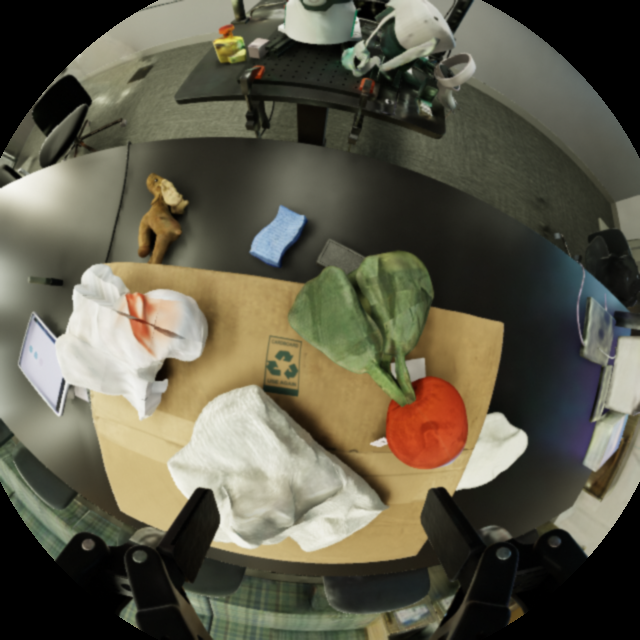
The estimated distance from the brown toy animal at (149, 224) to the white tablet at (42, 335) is 0.501 m.
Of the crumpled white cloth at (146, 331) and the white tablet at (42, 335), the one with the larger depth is the white tablet.
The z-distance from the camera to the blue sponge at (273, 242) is 0.438 m.
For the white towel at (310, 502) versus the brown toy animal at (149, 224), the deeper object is the brown toy animal.
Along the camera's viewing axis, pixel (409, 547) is 0.226 m out.
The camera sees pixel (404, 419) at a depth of 0.162 m.
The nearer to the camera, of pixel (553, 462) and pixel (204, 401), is pixel (204, 401).
